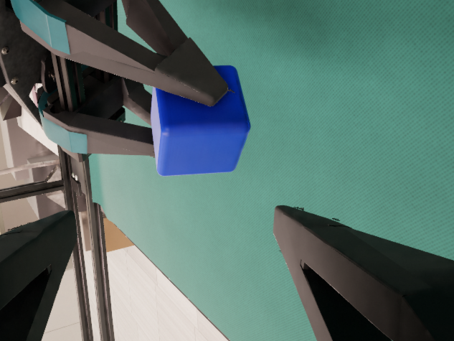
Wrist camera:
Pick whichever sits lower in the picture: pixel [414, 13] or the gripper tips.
the gripper tips
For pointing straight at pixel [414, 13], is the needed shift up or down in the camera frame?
up
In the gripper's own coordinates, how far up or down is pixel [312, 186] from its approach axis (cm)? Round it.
5 cm down
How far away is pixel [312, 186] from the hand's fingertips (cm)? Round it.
14 cm
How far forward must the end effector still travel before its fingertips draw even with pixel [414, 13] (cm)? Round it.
7 cm
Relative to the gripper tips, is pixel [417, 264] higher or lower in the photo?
lower
